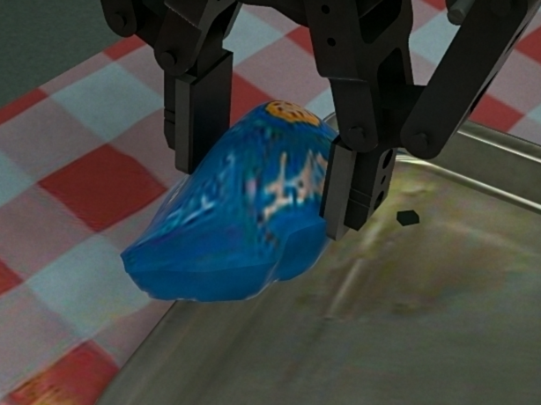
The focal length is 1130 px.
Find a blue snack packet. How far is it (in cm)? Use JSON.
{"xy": [237, 227], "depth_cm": 33.3}
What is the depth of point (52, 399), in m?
0.41
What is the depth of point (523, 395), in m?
0.43
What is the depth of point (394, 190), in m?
0.51
